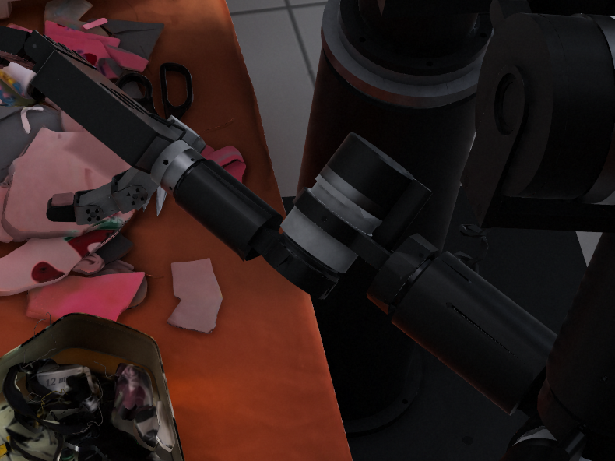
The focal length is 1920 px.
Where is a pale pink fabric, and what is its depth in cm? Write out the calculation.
Position in the image: (196, 274)
Edges: (173, 293), (222, 297)
Apparent size = √((222 - 173)² + (297 - 293)²) = 49 px
True size ≈ 4.9 cm
Depth = focal length × true size / apparent size = 1920 × 4.9 / 49 = 192.0 cm
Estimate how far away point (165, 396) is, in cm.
179.7
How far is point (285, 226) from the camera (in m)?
1.638
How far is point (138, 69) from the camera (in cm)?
209.7
